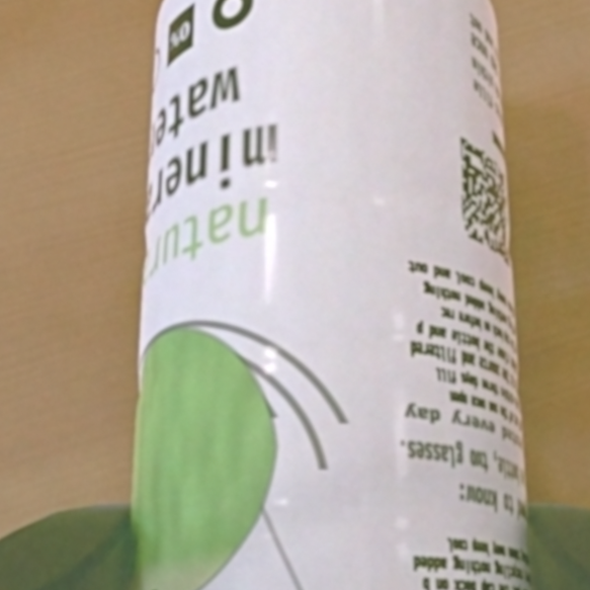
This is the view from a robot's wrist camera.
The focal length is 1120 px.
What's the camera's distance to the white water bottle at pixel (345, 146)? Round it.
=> That's 6 inches.
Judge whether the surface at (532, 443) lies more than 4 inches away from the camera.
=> Yes
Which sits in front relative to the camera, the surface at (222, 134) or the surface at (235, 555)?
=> The closer one is the surface at (235, 555).
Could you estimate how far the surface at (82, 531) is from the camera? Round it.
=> It's about 6 inches away.
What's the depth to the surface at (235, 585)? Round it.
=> Depth: 6 inches.
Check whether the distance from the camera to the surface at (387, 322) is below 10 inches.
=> Yes
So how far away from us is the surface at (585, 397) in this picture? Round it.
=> Depth: 9 inches.
